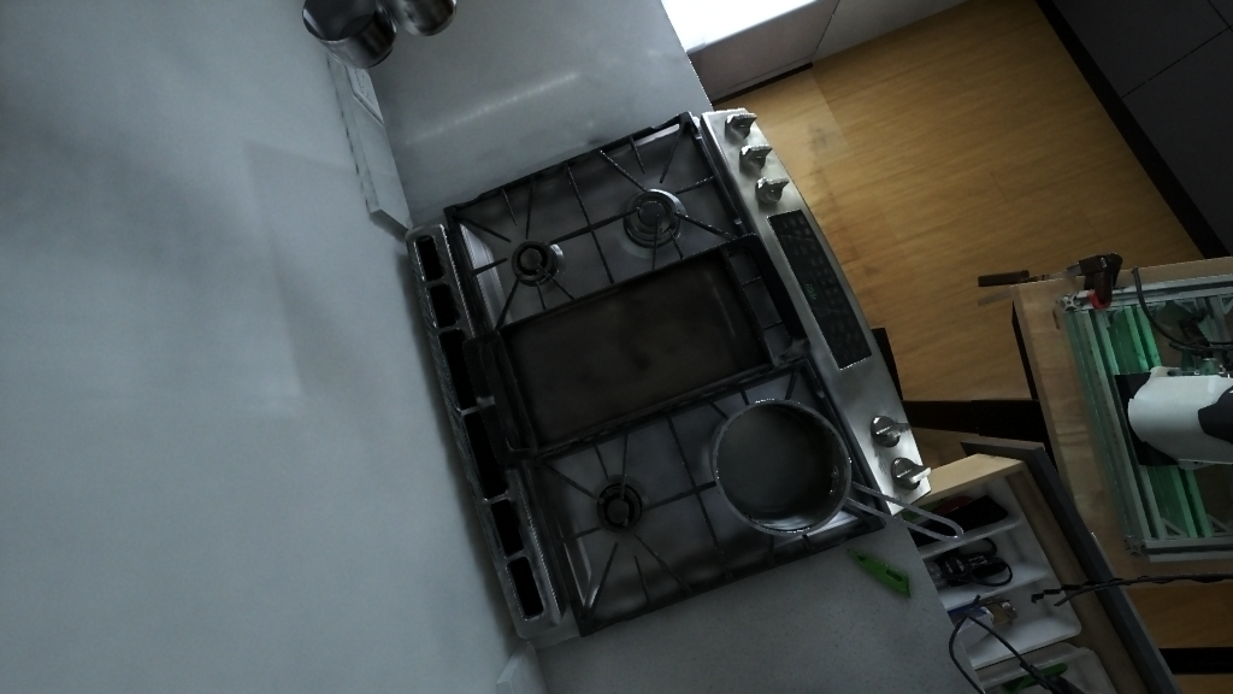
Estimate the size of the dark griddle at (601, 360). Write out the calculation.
Physical span ≈ 52.7 cm
Edges: (478, 407), (788, 291)
Span in pixels = √((788 − 478)² + (407 − 291)²) = 331 px
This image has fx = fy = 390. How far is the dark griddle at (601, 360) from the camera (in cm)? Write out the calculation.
Distance = focal length × physical span / span in pixels = 390 × 52.7 / 331 = 62.1 cm
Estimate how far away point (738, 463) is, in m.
0.602
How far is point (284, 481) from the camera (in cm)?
35.8
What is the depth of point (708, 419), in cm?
69.3
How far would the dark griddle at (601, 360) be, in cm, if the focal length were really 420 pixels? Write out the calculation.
Distance = focal length × physical span / span in pixels = 420 × 52.7 / 331 = 66.9 cm
